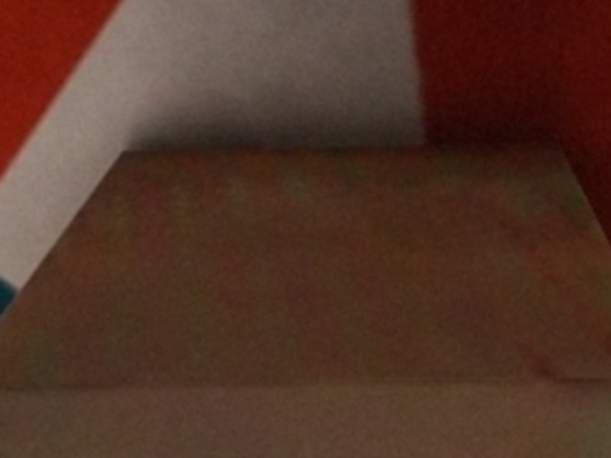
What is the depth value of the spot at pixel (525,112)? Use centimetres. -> Roughly 13.5 cm
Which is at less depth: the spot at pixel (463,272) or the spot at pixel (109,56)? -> The spot at pixel (463,272)
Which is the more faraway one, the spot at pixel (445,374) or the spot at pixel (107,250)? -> The spot at pixel (107,250)
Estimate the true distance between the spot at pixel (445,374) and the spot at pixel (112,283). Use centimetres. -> Roughly 3.6 cm
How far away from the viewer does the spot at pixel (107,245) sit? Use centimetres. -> Roughly 11.1 cm
